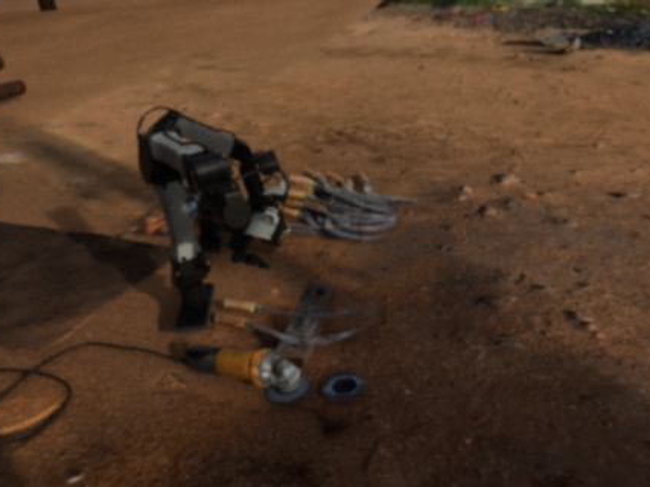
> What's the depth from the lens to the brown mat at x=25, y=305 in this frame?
1.64m
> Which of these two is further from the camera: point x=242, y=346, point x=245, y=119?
point x=245, y=119
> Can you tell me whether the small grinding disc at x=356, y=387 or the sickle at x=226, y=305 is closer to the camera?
the small grinding disc
